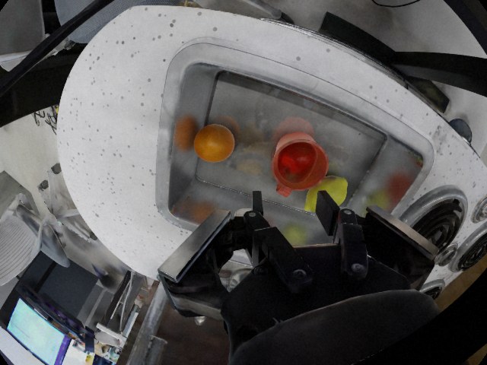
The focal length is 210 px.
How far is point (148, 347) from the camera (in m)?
0.14
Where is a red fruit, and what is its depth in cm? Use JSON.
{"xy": [300, 161], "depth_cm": 17.9}
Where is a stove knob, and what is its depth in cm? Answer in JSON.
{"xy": [444, 257], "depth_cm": 19.2}
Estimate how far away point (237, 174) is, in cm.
25.3
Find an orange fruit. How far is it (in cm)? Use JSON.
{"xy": [213, 137], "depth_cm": 19.5}
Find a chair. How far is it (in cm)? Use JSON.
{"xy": [28, 239], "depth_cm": 63.6}
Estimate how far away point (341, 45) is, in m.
0.20
